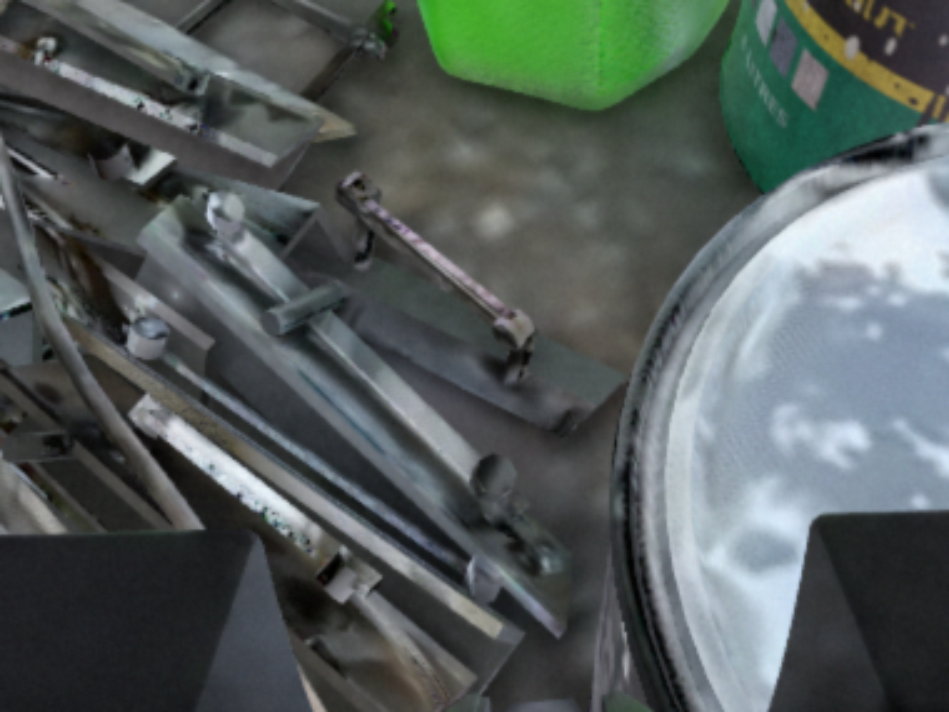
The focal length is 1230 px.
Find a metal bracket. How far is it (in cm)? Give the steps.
Position in the image: (423, 600)
Edge pixels: (134, 321), (506, 659)
Size in the image = √((506 − 134)² + (659 − 321)²) = 503 px
True size ≈ 14.8 cm
Depth = focal length × true size / size in the image = 1230 × 14.8 / 503 = 36.2 cm
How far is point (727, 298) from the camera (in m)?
0.22
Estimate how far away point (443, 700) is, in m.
0.31
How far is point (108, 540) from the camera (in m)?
0.05
